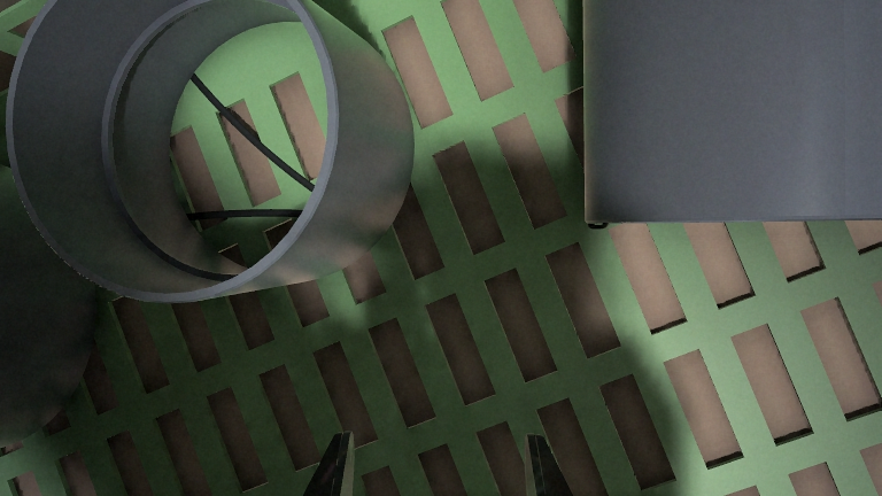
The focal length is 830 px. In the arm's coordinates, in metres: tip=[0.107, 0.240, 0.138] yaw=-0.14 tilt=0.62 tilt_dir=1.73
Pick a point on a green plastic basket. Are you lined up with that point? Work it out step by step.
Green plastic basket: pixel (682, 262)
Where the gripper would land if lowered straight down: (507, 357)
Error right in the picture ≈ 0.043 m
Error up in the picture ≈ 0.024 m
Picture right, in the arm's axes = (cos(yaw), sin(yaw)) = (cos(-0.14), sin(-0.14)) = (0.990, -0.140)
Picture up, in the arm's axes = (-sin(yaw), cos(yaw)) = (0.140, 0.990)
Move = error right · picture right + error up · picture up = 0.043 · (0.990, -0.140) + 0.024 · (0.140, 0.990) = (0.046, 0.018) m
New position = tip + move = (0.107, 0.240) + (0.046, 0.018) = (0.153, 0.258) m
Distance to move = √(0.046² + 0.018²) = 0.049 m
Lined up (within 0.02 m)? 0.049 ≥ 0.02, so no
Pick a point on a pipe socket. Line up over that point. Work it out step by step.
Pipe socket: pixel (123, 202)
Where the gripper would land if lowered straight down: (507, 357)
Error right in the picture ≈ -0.086 m
Error up in the picture ≈ 0.039 m
Picture right, in the arm's axes = (cos(yaw), sin(yaw)) = (cos(-0.14), sin(-0.14)) = (0.990, -0.140)
Picture up, in the arm's axes = (-sin(yaw), cos(yaw)) = (0.140, 0.990)
Move = error right · picture right + error up · picture up = -0.086 · (0.990, -0.140) + 0.039 · (0.140, 0.990) = (-0.080, 0.051) m
New position = tip + move = (0.107, 0.240) + (-0.080, 0.051) = (0.027, 0.291) m
Distance to move = √((-0.080)² + 0.051²) = 0.095 m
Lined up to begin with (within 0.02 m)? 0.095 ≥ 0.02, so no
